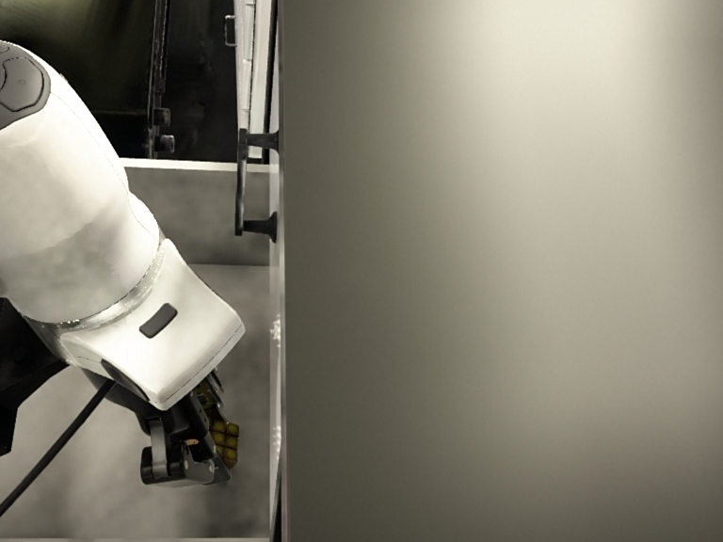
From where the camera sits, does pixel 574,265 lie nearer than pixel 587,64? Yes
Give the depth of pixel 392,126 relative to the camera. Measure in centimeters. Leave out the unit. 58.5
How far is pixel 34,469 from where the picture was taken? Measure in centimeters. Leave out the unit. 61.7
i need the depth for pixel 203,529
Measure in centimeters. Leave out the unit. 81.4
